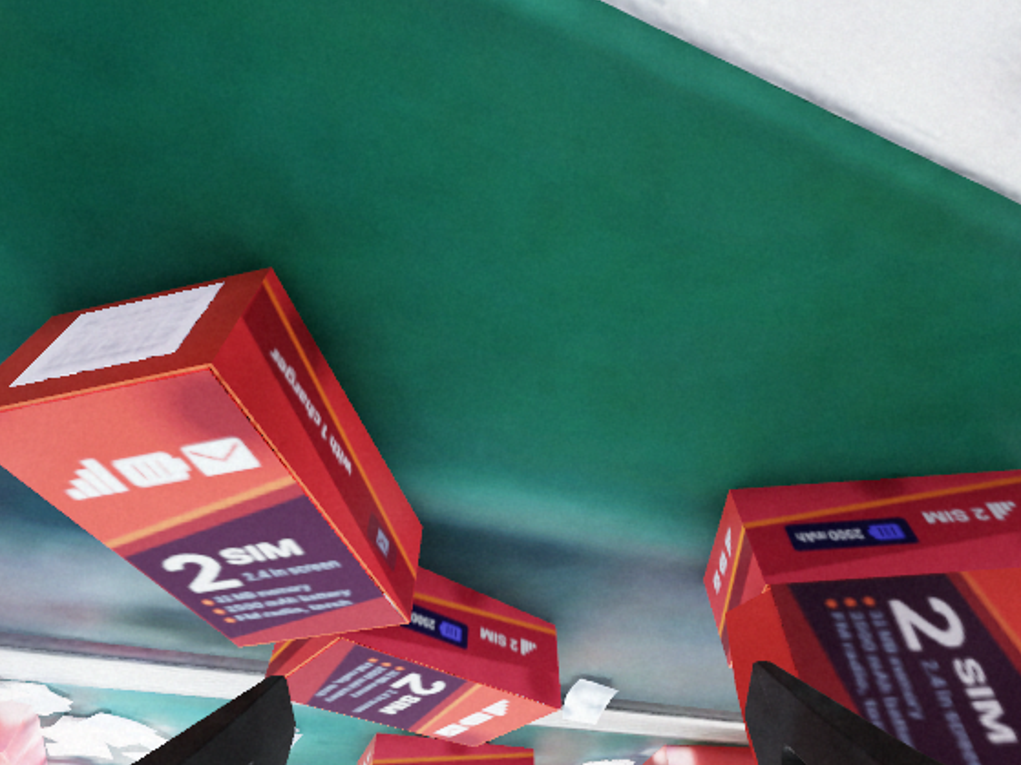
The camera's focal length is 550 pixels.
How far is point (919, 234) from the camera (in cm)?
18.0
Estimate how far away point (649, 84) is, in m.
0.15
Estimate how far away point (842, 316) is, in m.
0.20
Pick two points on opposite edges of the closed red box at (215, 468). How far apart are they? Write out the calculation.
Actual size ≈ 10.5 cm
Endpoints: (138, 570), (313, 341)
Apparent size = sqrt((313 - 138)^2 + (570 - 341)^2) = 288 px
